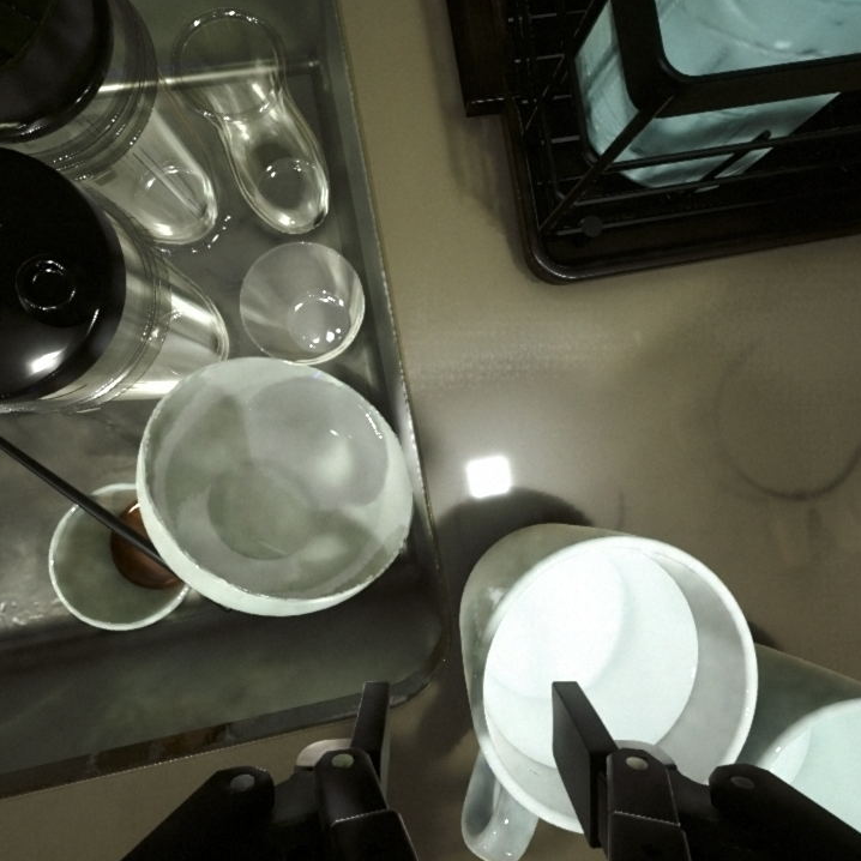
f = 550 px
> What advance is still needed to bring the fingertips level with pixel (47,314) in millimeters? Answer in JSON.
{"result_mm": 31}
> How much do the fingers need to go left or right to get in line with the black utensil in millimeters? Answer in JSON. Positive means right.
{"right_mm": -217}
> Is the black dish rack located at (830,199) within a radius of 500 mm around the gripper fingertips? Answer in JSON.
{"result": true}
